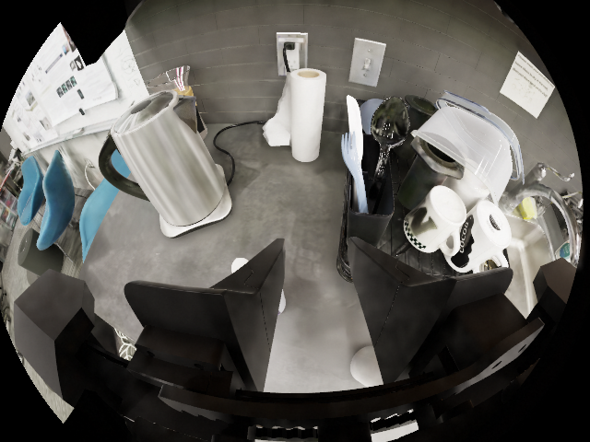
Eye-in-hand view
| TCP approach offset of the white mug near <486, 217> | 4.6in |
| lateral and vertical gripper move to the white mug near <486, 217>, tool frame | Right by 10.9in and down by 1.2in |
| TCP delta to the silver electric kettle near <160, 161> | Left by 8.0in, up by 1.3in and forward by 6.6in |
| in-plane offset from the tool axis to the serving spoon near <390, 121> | Right by 4.9in and up by 3.3in |
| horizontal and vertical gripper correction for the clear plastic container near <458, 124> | Right by 8.9in and up by 3.8in |
